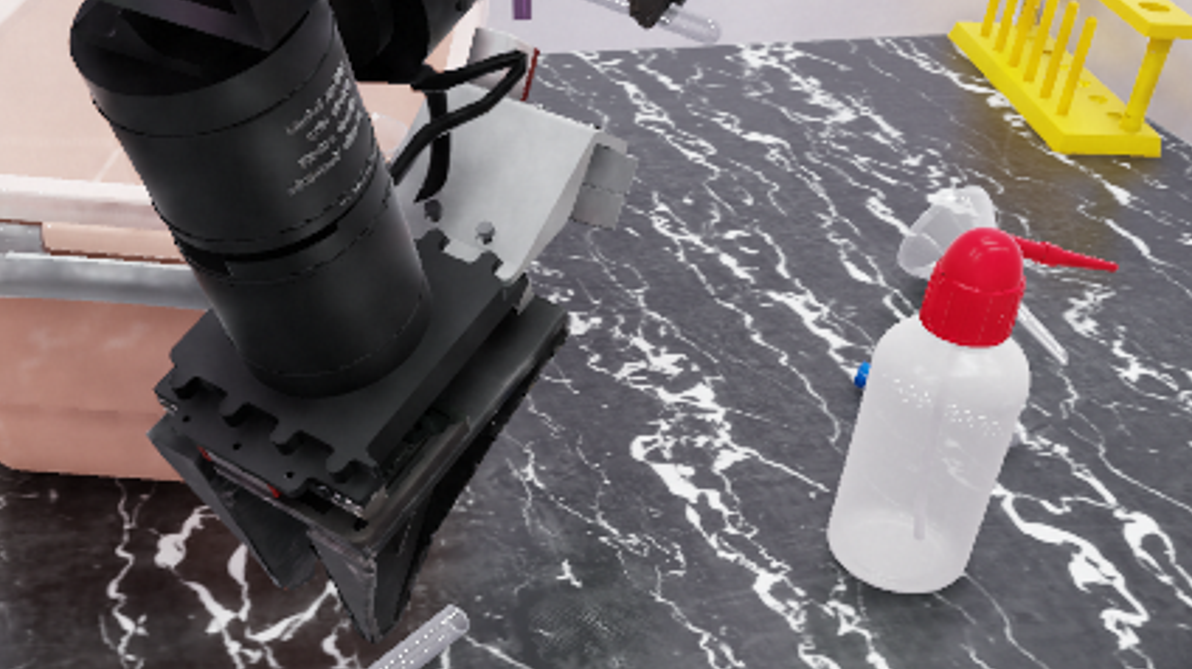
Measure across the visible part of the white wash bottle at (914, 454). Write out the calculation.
Actual size ≈ 5.8 cm
Opposite edges: (852, 438), (997, 477)
Apparent size = √((997 - 852)² + (477 - 438)²) = 150 px
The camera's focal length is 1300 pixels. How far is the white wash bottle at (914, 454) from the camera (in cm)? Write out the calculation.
Distance from the camera = focal length × actual size / apparent size = 1300 × 5.8 / 150 = 50.3 cm
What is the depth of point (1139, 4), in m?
0.904
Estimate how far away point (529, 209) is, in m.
0.378
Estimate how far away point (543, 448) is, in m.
0.601
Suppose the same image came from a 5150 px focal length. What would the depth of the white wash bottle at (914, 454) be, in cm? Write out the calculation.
Distance from the camera = focal length × actual size / apparent size = 5150 × 5.8 / 150 = 199.1 cm
